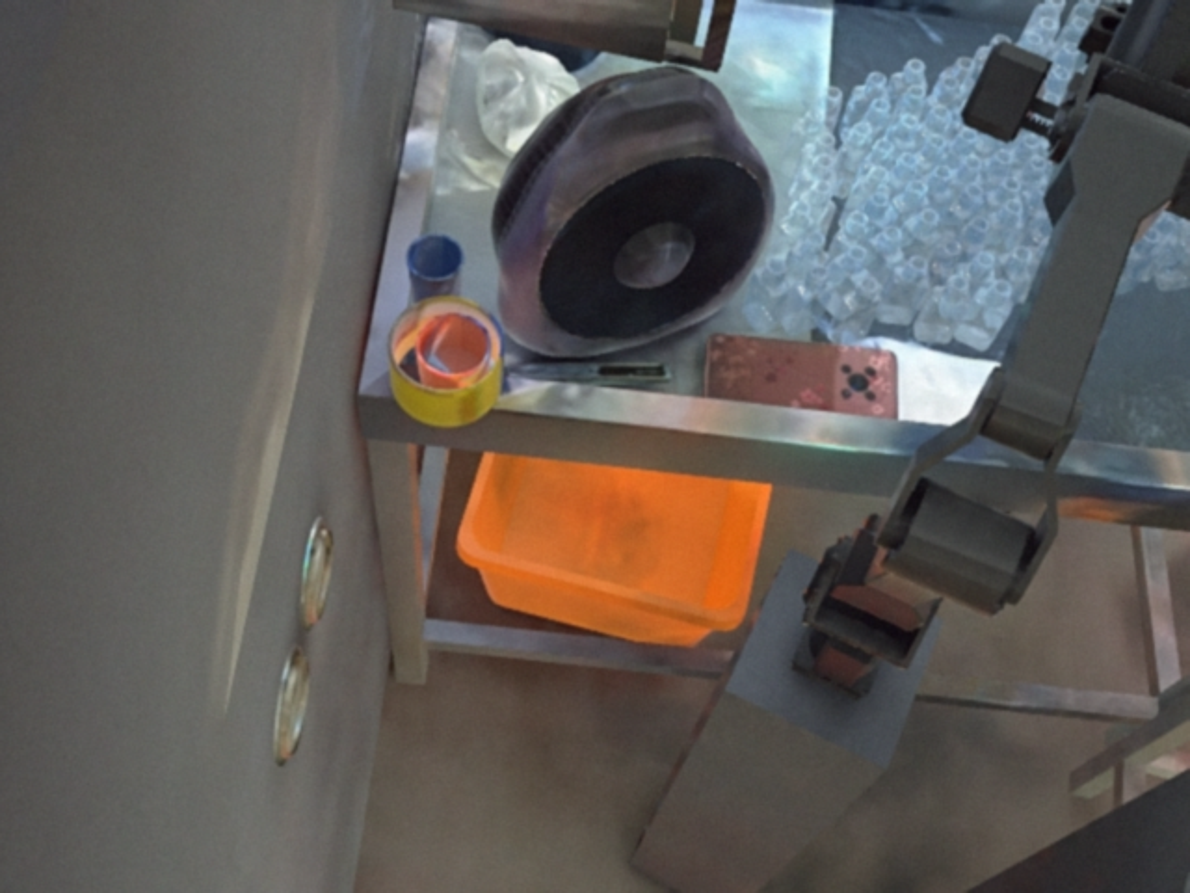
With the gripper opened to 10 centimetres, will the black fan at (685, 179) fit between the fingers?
No

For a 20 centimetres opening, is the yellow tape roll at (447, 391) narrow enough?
Yes

